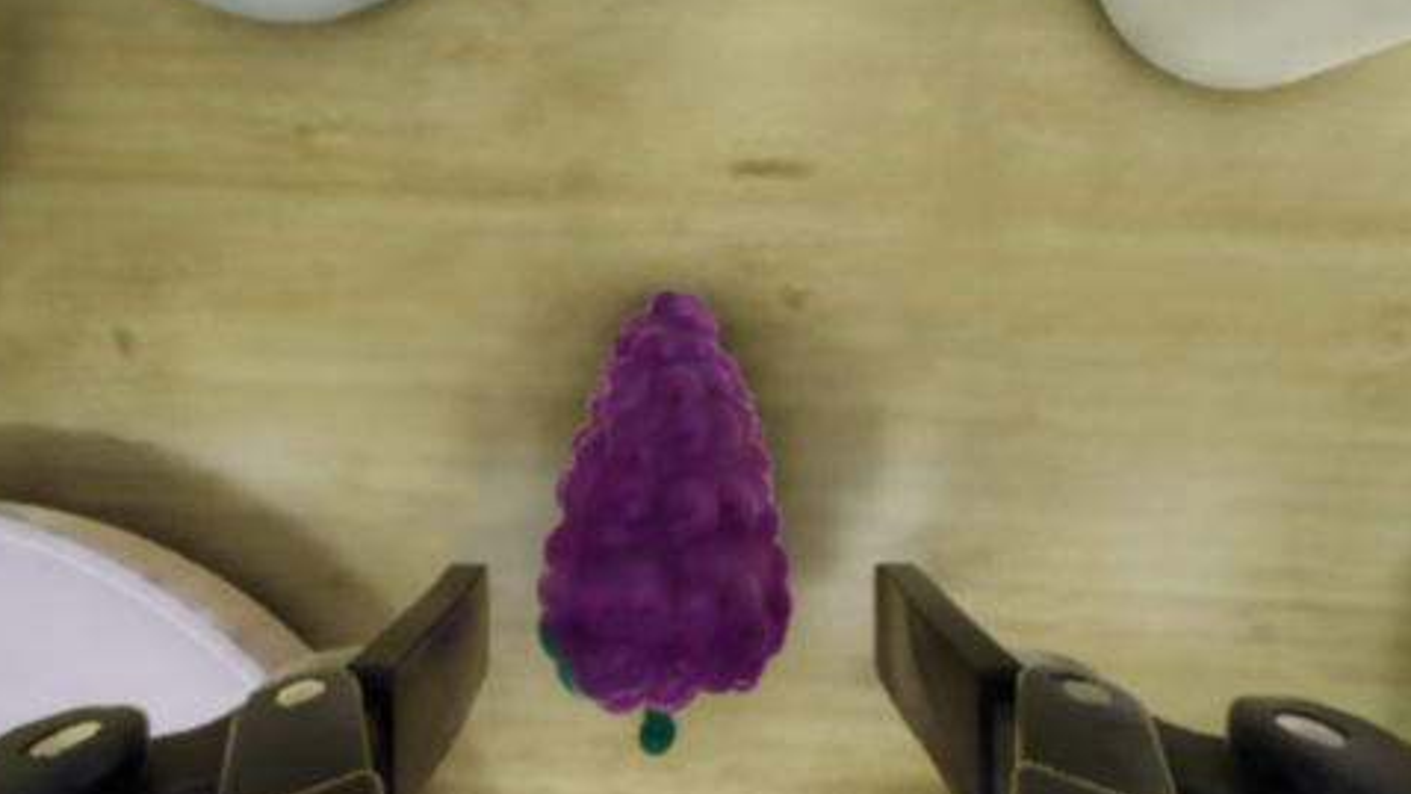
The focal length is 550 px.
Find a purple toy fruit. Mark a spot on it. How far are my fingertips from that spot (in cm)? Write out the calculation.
Where the fingertips would meet: at (681, 601), depth ~ 11.5 cm
Purple toy fruit: at (644, 615), depth ~ 8.2 cm
Ahead = object depth - fingertip depth = 8.2 - 11.5 = -3.3 cm
Right of the fingertips ~ -0.6 cm
Down from the fingertips ~ -1.2 cm
Total distance = sqrt(ahead**2 + right**2 + down**2) = sqrt((-3.3)**2 + (-0.6)**2 + (-1.2)**2) = 3.6 cm
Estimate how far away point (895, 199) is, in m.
0.127
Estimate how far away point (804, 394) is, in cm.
12.8
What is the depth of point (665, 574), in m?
0.087
